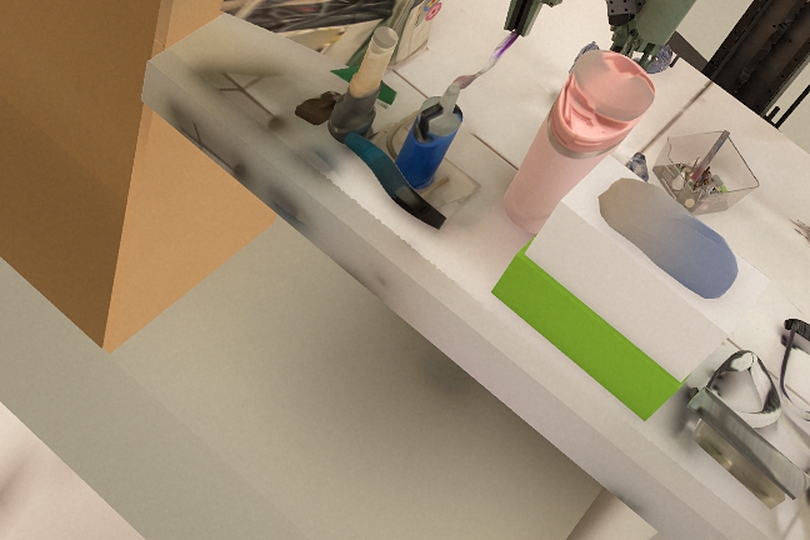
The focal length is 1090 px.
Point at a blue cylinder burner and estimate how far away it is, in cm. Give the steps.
Pixel: (420, 159)
Edge pixels: (412, 126), (449, 144)
Size in the image = √((449 − 412)² + (144 − 126)²) = 41 px
True size ≈ 4.8 cm
Depth = focal length × true size ÷ size in the image = 1090 × 4.8 ÷ 41 = 127.6 cm
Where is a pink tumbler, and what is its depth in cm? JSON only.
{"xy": [575, 115], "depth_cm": 117.4}
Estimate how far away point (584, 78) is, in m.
1.15
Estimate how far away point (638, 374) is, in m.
1.18
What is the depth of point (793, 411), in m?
1.25
